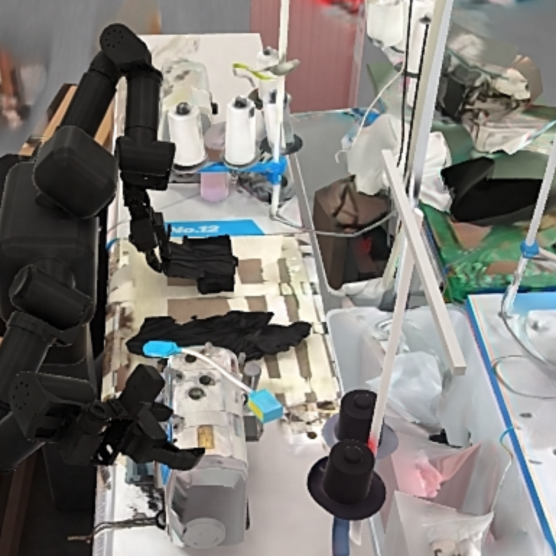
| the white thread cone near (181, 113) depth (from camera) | 2.28m |
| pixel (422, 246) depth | 1.22m |
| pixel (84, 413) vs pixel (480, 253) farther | pixel (480, 253) |
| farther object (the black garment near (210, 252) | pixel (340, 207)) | pixel (340, 207) |
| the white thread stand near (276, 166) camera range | 2.41m |
